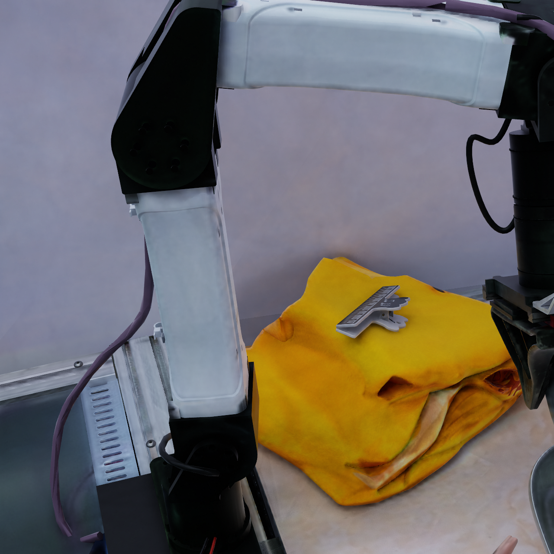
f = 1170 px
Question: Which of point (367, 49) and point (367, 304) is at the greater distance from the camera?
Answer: point (367, 304)

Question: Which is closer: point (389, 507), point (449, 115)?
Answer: point (389, 507)

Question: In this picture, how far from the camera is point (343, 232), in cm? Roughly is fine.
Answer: 123

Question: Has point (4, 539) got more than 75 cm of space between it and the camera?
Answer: yes

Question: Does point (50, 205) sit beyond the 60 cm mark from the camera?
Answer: yes

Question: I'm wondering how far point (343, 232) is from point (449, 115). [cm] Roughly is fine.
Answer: 16

